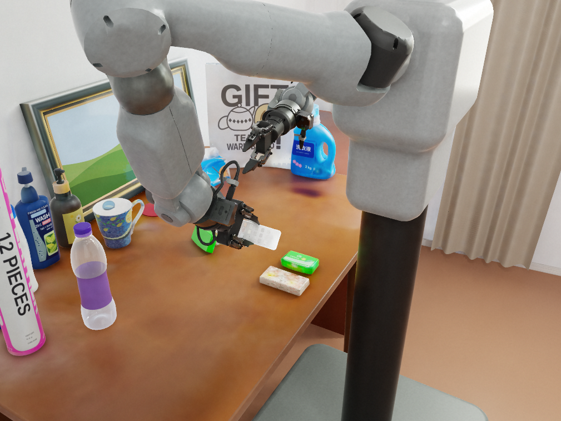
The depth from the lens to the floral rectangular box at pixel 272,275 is 117.2 centimetres.
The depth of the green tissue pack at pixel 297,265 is 120.8 centimetres.
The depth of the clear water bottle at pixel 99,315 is 100.7 centimetres.
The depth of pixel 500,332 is 214.4 centimetres.
